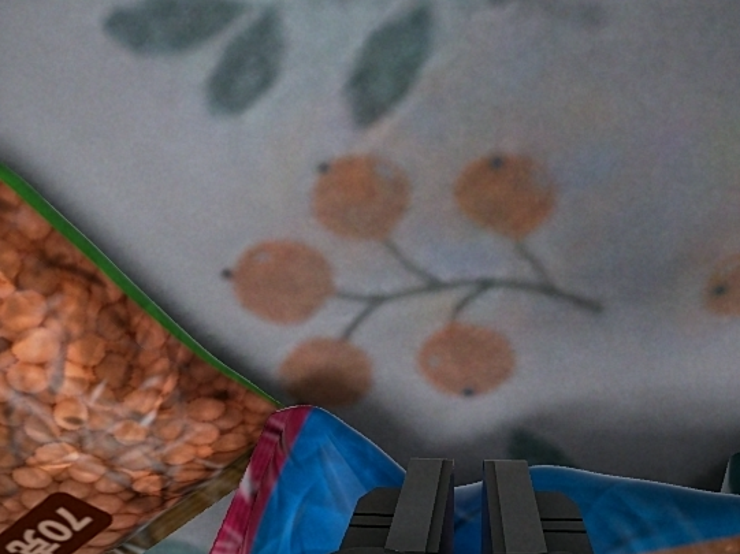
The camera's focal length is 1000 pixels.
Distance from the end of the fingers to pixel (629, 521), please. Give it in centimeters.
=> Roughly 5.5 cm.
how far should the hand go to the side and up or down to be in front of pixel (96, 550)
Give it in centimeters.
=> Slide 9.0 cm to the left and 4.1 cm down.
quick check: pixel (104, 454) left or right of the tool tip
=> Looks like left.
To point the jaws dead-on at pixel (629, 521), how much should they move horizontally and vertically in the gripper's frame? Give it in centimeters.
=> The sideways and vertical offset from the gripper's axis to pixel (629, 521) is 3.2 cm to the right and 1.5 cm down.
